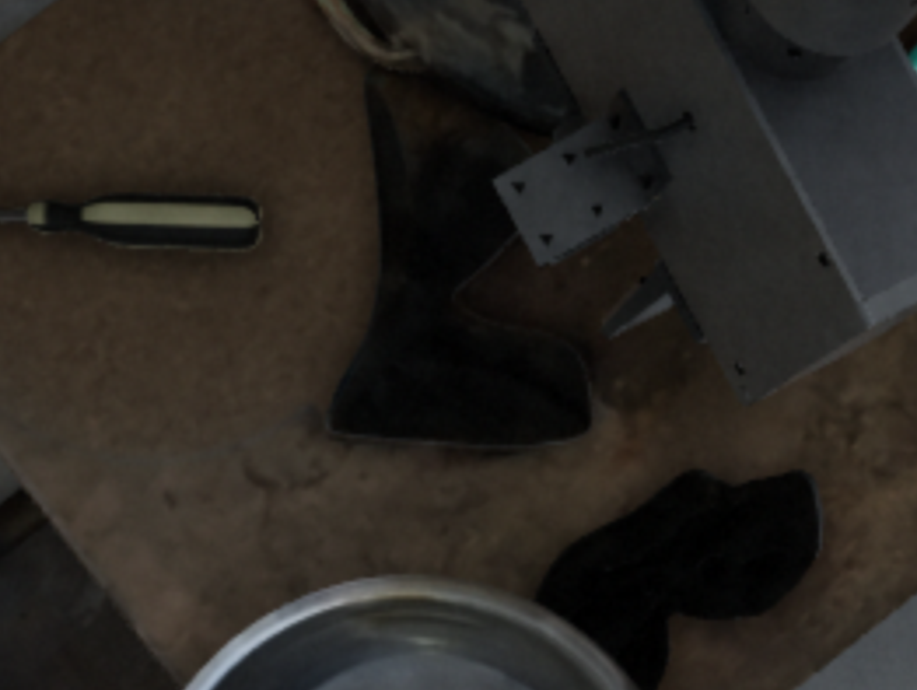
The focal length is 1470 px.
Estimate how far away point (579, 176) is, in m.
0.401
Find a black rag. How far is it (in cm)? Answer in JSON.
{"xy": [418, 359], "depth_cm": 56.8}
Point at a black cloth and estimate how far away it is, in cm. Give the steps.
Location: (726, 576)
Opposite edges: (646, 501), (731, 619)
Apparent span = √((731 - 646)² + (619 - 501)²) = 145 px
Physical span ≈ 5.8 cm
Distance from the camera = focal length · physical span / apparent span = 1470 · 5.8 / 145 = 58.8 cm
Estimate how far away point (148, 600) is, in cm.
58.2
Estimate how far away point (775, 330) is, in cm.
37.7
